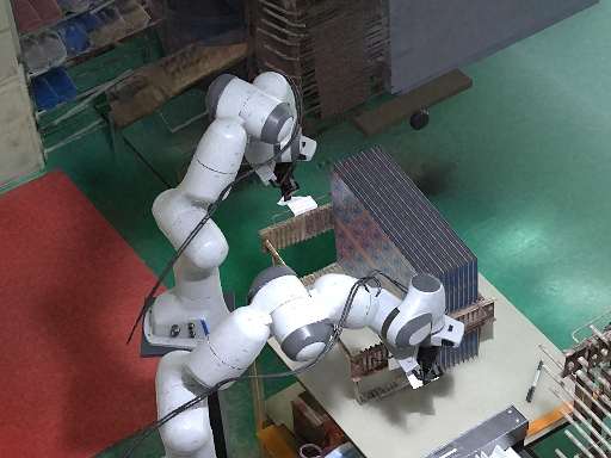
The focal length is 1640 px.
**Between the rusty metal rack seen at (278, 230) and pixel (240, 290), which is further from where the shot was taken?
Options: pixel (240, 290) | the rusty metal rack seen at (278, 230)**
pixel (240, 290)

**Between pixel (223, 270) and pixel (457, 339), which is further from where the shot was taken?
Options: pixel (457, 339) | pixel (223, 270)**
pixel (223, 270)

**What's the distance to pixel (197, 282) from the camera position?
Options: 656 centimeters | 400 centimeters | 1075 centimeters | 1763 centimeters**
400 centimeters

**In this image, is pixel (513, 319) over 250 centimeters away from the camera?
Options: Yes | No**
Yes

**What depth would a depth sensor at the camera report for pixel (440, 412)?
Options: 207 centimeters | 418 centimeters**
418 centimeters

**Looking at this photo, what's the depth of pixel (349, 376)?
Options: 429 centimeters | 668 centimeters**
429 centimeters

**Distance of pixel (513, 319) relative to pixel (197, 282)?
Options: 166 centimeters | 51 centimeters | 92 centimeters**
92 centimeters

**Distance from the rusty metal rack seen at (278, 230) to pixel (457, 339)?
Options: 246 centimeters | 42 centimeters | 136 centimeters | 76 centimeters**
76 centimeters

